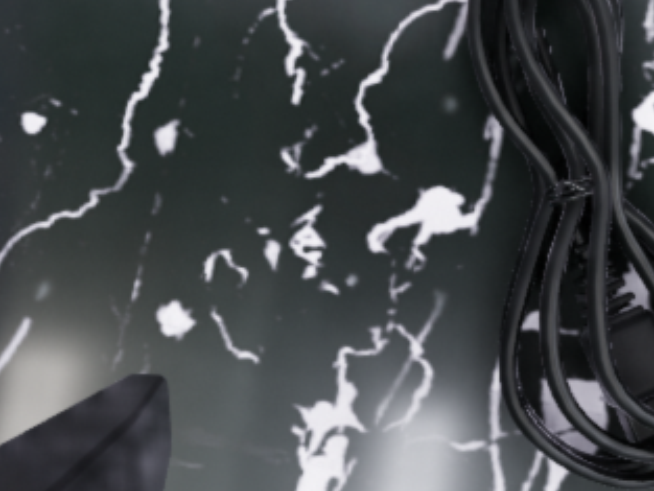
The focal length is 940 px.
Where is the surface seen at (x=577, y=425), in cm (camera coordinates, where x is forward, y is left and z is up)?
(17.0, -4.6, -3.3)

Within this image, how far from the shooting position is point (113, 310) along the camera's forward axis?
0.188 m

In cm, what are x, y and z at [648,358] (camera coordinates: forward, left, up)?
(17.2, -6.1, -2.1)

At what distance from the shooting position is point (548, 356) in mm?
171

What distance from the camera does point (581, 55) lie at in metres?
0.190

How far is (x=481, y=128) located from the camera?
0.620ft

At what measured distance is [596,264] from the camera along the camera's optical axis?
0.169 meters

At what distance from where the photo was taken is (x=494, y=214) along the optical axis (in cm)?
18.7

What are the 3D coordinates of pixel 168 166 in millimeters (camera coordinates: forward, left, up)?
(191, 32, 16)

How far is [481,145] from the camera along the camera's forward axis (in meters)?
0.188

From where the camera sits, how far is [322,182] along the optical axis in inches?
7.45

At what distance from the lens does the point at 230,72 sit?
0.193 metres
